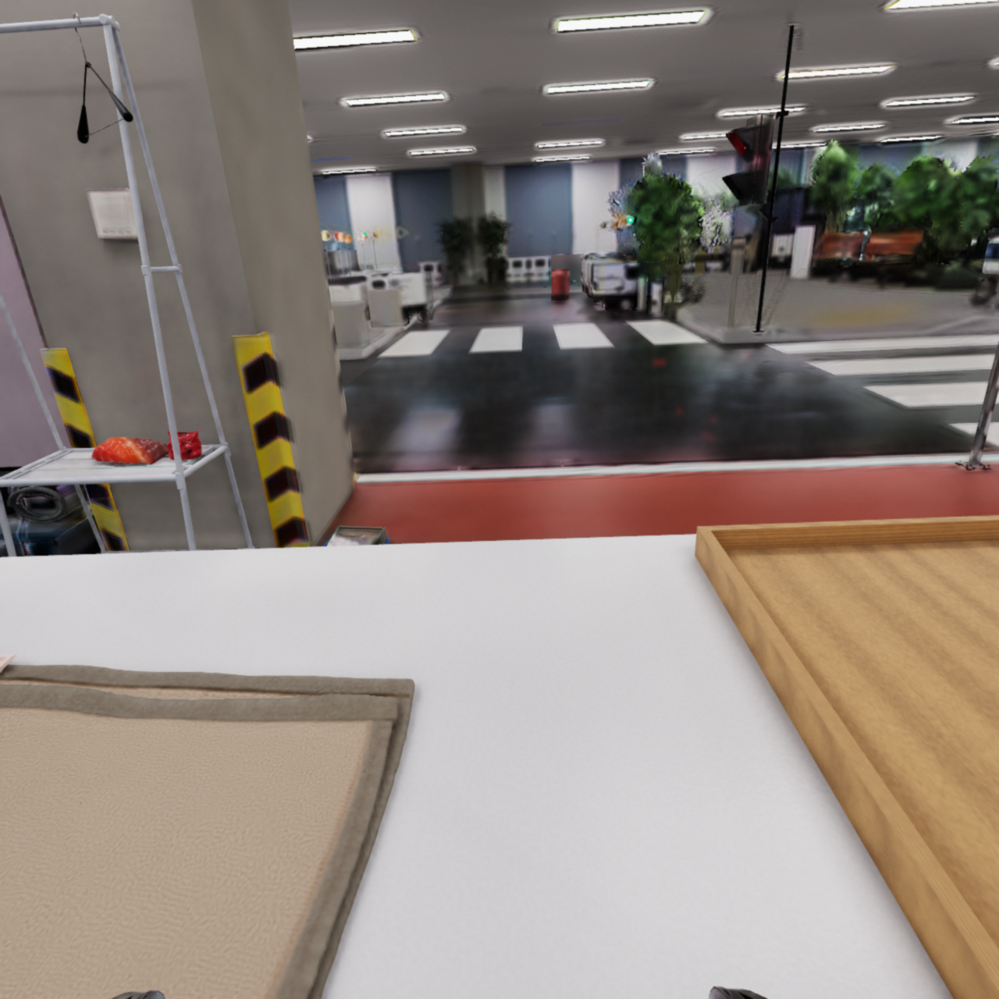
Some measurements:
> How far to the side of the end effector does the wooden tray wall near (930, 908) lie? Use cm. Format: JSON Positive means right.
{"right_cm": 15.6}
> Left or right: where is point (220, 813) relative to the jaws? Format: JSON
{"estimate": "left"}
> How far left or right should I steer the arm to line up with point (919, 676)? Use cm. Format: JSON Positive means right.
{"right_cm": 23.5}
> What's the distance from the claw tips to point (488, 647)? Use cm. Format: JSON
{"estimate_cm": 29.2}
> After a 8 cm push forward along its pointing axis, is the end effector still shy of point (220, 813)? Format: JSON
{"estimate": true}
